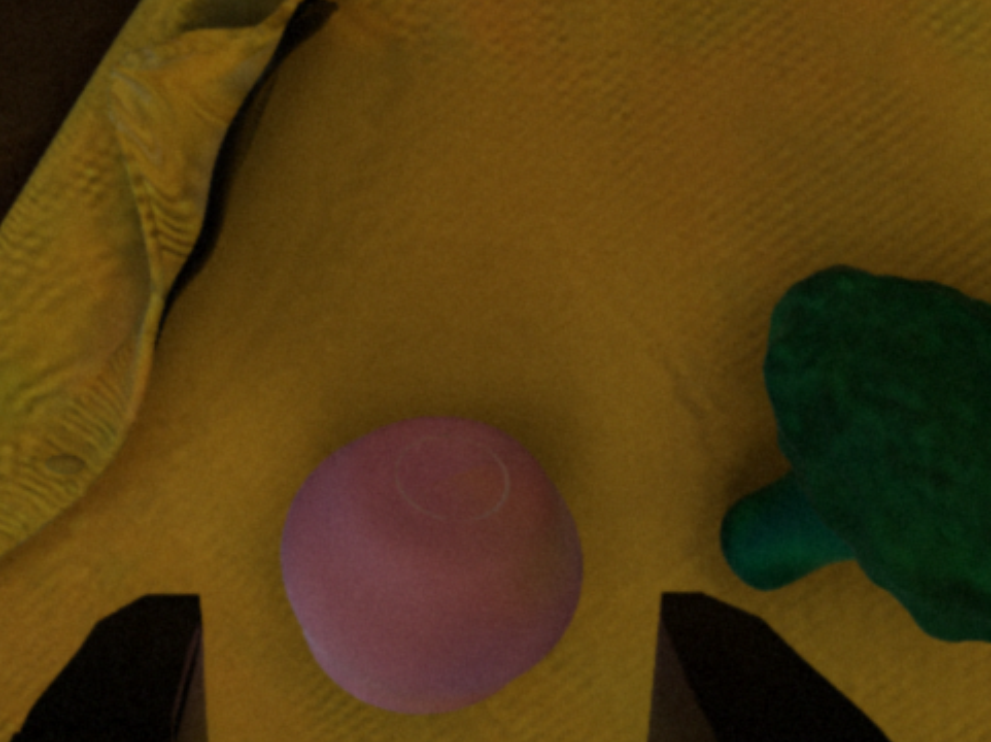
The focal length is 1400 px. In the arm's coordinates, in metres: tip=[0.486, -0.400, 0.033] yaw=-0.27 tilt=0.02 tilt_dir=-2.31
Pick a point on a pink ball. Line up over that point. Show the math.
Pink ball: at (369, 549)
Going straight down, the gripper lands at: (427, 640)
Offset right in the image ~ -0.007 m
Offset up in the image ~ 0.010 m
Image right, in the arm's axes = (cos(yaw), sin(yaw)) = (cos(-0.27), sin(-0.27)) = (0.964, -0.267)
Image up, in the arm's axes = (-sin(yaw), cos(yaw)) = (0.267, 0.964)
Move = offset right * image right + offset up * image up = -0.007 * (0.964, -0.267) + 0.010 * (0.267, 0.964) = (-0.004, 0.012) m
Target = tip + move = (0.486, -0.400) + (-0.004, 0.012) = (0.482, -0.388) m
Length of the move = sqrt((-0.004)**2 + 0.012**2) = 0.013 m
Already lined up (within 0.02 m)? 0.013 < 0.02, so yes
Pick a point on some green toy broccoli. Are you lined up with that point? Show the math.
Green toy broccoli: at (872, 363)
Going straight down, the gripper lands at: (427, 640)
Offset right in the image ~ 0.055 m
Offset up in the image ~ 0.037 m
Image right, in the arm's axes = (cos(yaw), sin(yaw)) = (cos(-0.27), sin(-0.27)) = (0.964, -0.267)
Image up, in the arm's axes = (-sin(yaw), cos(yaw)) = (0.267, 0.964)
Move = offset right * image right + offset up * image up = 0.055 * (0.964, -0.267) + 0.037 * (0.267, 0.964) = (0.063, 0.021) m
Target = tip + move = (0.486, -0.400) + (0.063, 0.021) = (0.549, -0.379) m
Length of the move = sqrt(0.063**2 + 0.021**2) = 0.066 m
Lined up (within 0.02 m)? 0.066 >= 0.02, so no
